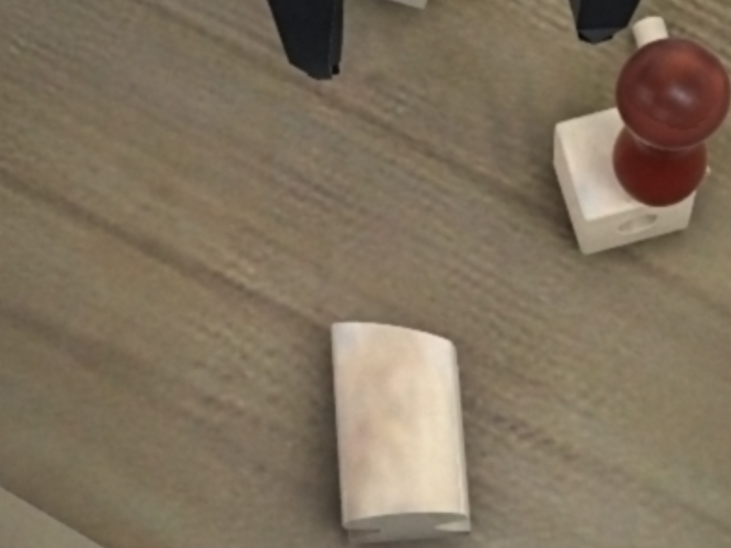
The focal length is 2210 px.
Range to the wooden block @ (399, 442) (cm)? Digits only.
55.5

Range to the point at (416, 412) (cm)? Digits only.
55.8

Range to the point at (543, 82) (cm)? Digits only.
61.9

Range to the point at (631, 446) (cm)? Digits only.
58.4

